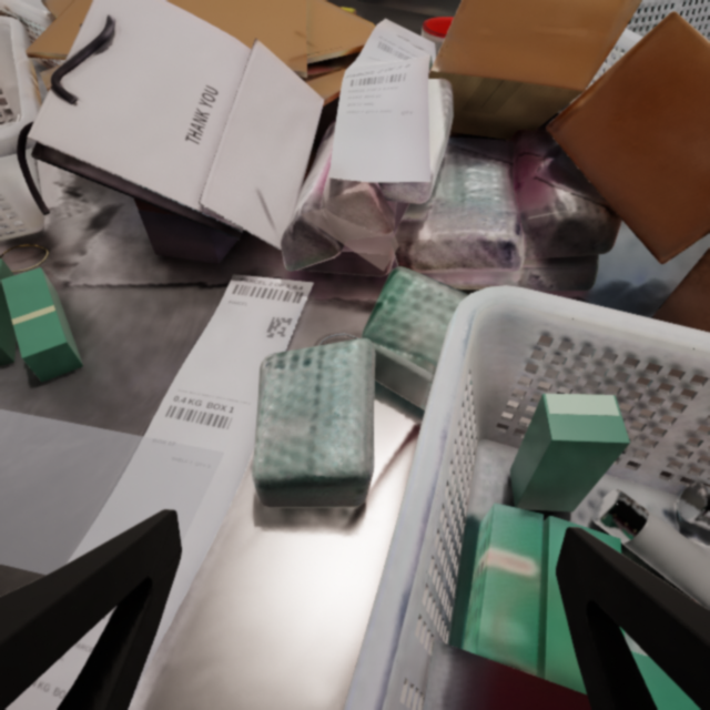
### Depth reading at the green box near x=557, y=464? Answer in cm. Number only.
25.0

### Determine whether the white paper gift bag near x=183, y=88 is positioned farther from the camera than the spot at pixel x=68, y=256. (Y/N)
N

### What is the depth value of the spot at pixel x=429, y=514? Answer in cm. Number only.
19.3

### Which is nearer in depth, the spot at pixel x=404, y=336 or the spot at pixel x=571, y=626?
spot at pixel x=571, y=626

